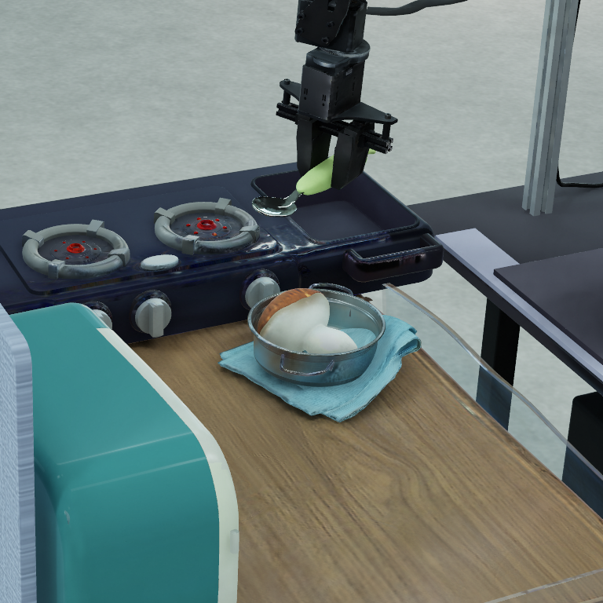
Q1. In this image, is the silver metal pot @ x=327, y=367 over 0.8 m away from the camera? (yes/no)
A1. Yes.

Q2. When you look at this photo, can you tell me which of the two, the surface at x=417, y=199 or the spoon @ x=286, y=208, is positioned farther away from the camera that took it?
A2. The surface at x=417, y=199.

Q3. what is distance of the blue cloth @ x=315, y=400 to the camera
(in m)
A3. 1.36 m.

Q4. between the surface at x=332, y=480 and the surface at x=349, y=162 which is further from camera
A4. The surface at x=349, y=162.

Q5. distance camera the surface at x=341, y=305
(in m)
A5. 1.43 m.

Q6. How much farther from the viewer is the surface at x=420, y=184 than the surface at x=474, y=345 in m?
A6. 0.50 m.

